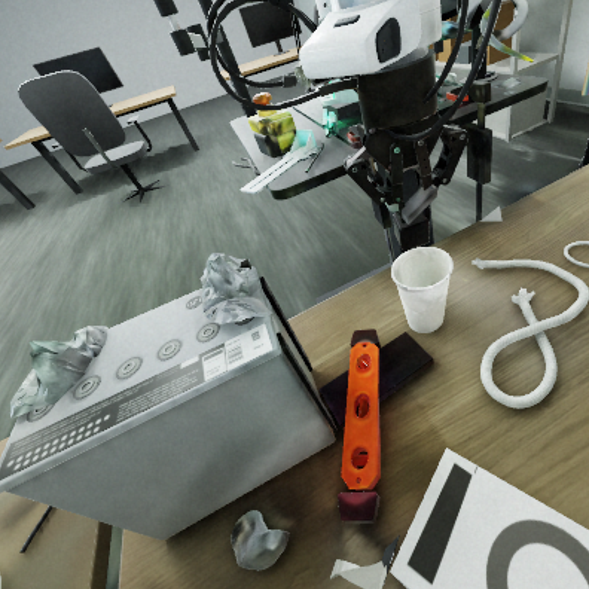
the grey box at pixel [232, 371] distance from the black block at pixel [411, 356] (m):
0.267
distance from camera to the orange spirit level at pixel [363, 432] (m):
0.393
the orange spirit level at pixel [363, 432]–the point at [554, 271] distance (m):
0.396
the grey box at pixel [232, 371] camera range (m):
0.293
